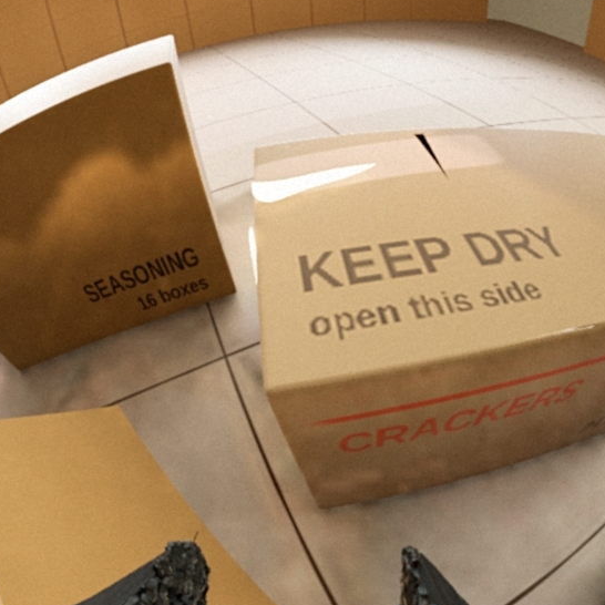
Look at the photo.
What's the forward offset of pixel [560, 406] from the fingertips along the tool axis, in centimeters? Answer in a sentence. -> Along where the gripper points, the separation between its tips and pixel [560, 406] is 17.1 cm.
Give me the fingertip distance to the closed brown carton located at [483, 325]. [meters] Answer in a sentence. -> From the fingertips, the distance to the closed brown carton located at [483, 325] comes to 0.141 m.
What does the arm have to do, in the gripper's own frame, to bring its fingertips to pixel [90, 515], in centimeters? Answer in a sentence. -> The fingertips will meet pixel [90, 515] after a gripper-frame move of 14.8 cm to the left, 8.6 cm down and 8.8 cm forward.
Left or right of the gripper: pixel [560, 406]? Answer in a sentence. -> The lateral correction needed for pixel [560, 406] is to the right.
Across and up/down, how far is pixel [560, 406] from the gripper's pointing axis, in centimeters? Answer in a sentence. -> To line the gripper up with pixel [560, 406] in its own frame, it should move 17.0 cm to the right and 4.7 cm down.
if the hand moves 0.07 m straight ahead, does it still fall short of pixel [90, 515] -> yes
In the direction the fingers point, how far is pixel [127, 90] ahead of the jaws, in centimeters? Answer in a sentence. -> The along-axis distance from the fingertips to pixel [127, 90] works out to 26.9 cm.
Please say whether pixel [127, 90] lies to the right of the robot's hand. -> no
